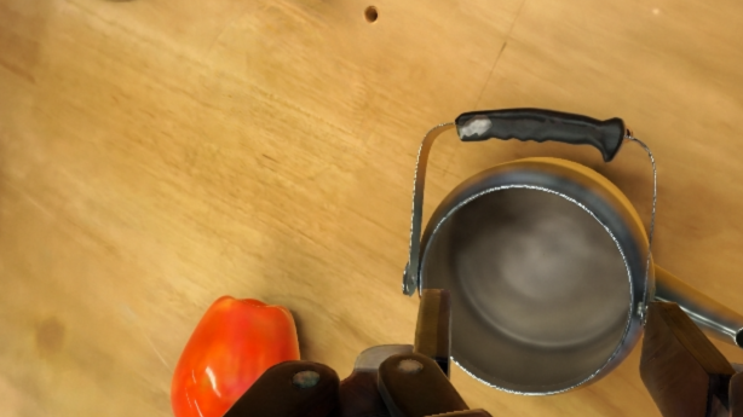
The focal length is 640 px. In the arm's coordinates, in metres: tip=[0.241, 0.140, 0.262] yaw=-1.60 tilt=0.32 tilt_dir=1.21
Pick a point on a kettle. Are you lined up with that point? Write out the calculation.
Kettle: at (514, 290)
Going straight down, the gripper lands at: (593, 213)
Error right in the image ≈ -0.040 m
Error up in the image ≈ -0.048 m
Image right, in the arm's axes = (cos(yaw), sin(yaw)) = (cos(-1.60), sin(-1.60)) = (-0.029, -1.000)
Image up, in the arm's axes = (-sin(yaw), cos(yaw)) = (1.000, -0.029)
Move = error right × image right + error up × image up = -0.040 × (-0.029, -1.000) + (-0.048) × (1.000, -0.029) = (-0.047, 0.041) m
Target = tip + move = (0.241, 0.140) + (-0.047, 0.041) = (0.194, 0.181) m
Distance to move = √((-0.047)² + 0.041²) = 0.062 m
Lined up (within 0.02 m)? 0.062 ≥ 0.02, so no
